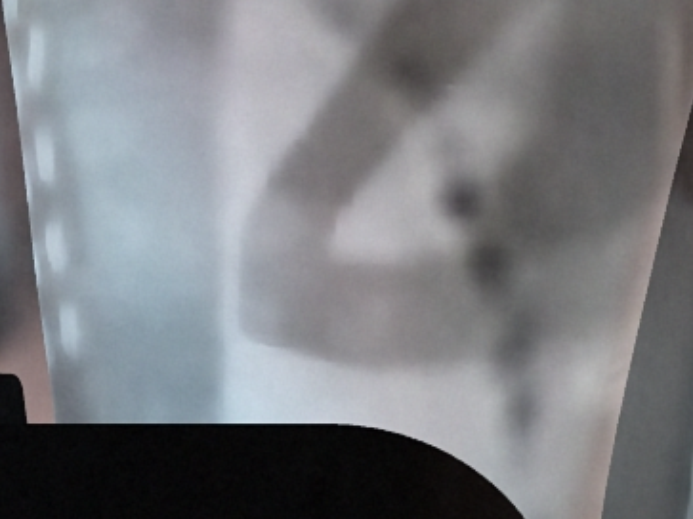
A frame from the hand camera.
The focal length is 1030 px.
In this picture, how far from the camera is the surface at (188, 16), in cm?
12.4 centimetres
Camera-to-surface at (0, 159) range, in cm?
18.3 centimetres
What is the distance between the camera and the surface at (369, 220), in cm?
11.8 centimetres
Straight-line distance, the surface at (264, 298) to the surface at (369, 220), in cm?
1.8 centimetres
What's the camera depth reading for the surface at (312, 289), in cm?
12.3 centimetres
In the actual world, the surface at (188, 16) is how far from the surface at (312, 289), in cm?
3.5 centimetres
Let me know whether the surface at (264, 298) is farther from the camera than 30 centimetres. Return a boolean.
false
